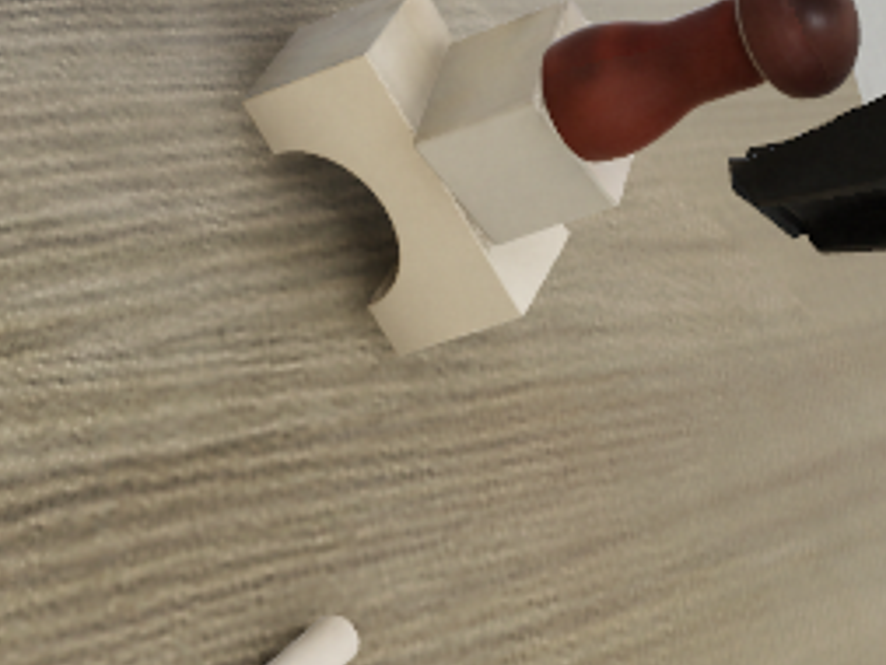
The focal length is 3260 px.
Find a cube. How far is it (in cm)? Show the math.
Location: (492, 99)
Opposite edges: (482, 31), (549, 227)
Apparent size = √((549 − 482)² + (227 − 31)²) = 207 px
True size ≈ 4.0 cm
Depth = focal length × true size ÷ apparent size = 3260 × 4.0 ÷ 207 = 63.0 cm
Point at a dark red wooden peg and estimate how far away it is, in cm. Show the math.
Location: (632, 103)
Opposite edges: (546, 105), (854, 2)
Apparent size = √((854 − 546)² + (105 − 2)²) = 325 px
True size ≈ 5.9 cm
Depth = focal length × true size ÷ apparent size = 3260 × 5.9 ÷ 325 = 59.2 cm
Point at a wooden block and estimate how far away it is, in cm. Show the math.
Location: (376, 50)
Opposite edges: (318, 21), (496, 324)
Apparent size = √((496 − 318)² + (324 − 21)²) = 351 px
True size ≈ 6.7 cm
Depth = focal length × true size ÷ apparent size = 3260 × 6.7 ÷ 351 = 62.2 cm
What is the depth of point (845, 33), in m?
0.567
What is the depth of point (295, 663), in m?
0.555
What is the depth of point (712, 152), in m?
0.767
